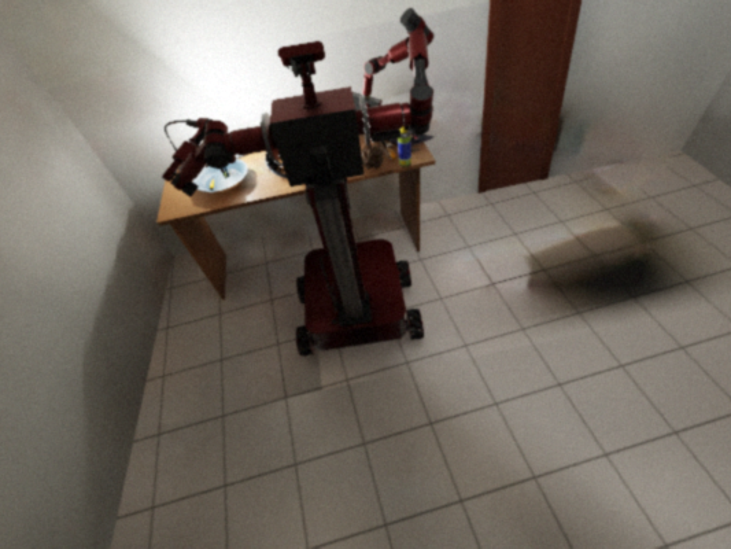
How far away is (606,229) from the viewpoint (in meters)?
2.577

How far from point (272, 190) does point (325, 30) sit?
0.873 meters

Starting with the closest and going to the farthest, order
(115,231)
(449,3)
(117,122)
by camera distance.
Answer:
(449,3) < (117,122) < (115,231)

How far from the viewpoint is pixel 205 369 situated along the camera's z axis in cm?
222.8

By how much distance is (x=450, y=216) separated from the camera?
283.3 centimetres

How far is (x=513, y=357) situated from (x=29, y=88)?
111.14 inches

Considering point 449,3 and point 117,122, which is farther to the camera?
point 117,122

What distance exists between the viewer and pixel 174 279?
8.963 feet

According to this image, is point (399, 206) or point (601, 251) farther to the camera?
point (399, 206)

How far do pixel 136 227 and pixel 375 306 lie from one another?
172.7cm

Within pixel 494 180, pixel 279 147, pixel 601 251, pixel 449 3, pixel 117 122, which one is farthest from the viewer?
pixel 494 180

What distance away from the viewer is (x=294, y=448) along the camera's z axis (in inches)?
74.34

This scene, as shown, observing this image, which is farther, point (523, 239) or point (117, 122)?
point (523, 239)

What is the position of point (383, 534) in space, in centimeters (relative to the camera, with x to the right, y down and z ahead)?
(7.8, 113.4, 162.1)

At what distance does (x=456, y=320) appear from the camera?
225.5cm

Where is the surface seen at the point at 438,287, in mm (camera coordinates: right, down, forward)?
(475, 84, 2424)

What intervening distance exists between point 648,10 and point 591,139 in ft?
2.662

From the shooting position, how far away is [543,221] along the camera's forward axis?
269.1 cm

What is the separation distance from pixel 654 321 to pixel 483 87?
1.708m

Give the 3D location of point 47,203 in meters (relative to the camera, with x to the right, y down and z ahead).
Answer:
(-1.511, -0.336, 1.748)

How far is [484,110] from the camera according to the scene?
242.9 centimetres

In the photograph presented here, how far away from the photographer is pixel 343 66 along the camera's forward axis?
6.832 feet

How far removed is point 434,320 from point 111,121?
2.183 metres
